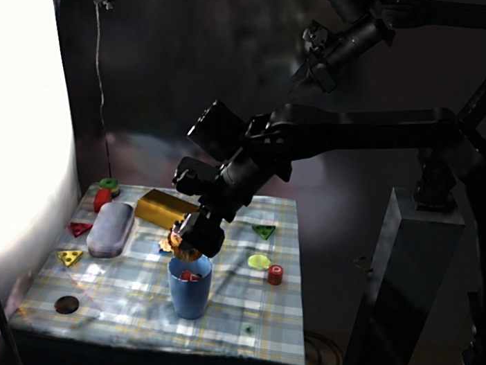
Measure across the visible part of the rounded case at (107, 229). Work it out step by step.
Real size ≈ 7.9 cm
Edge pixels: (94, 223), (128, 238)
Size in the image = √((128 - 94)² + (238 - 223)²) = 37 px
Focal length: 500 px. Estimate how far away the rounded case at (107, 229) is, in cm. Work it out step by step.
Depth = focal length × real size / size in the image = 500 × 7.9 / 37 = 106.8 cm
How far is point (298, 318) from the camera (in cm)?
91.5
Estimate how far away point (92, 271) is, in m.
1.01
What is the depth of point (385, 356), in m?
1.45
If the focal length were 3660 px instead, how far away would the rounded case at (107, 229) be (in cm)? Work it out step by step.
Depth = focal length × real size / size in the image = 3660 × 7.9 / 37 = 781.5 cm
